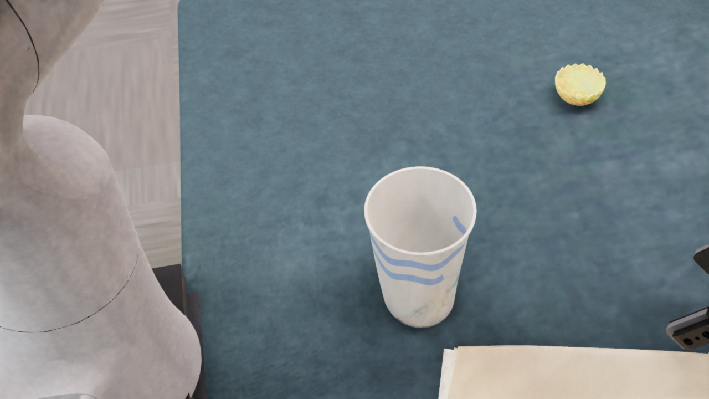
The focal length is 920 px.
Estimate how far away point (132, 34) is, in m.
2.162
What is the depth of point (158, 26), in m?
2.176
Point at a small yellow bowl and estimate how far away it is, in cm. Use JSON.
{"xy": [577, 87], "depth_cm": 89.5}
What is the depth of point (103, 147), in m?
1.924
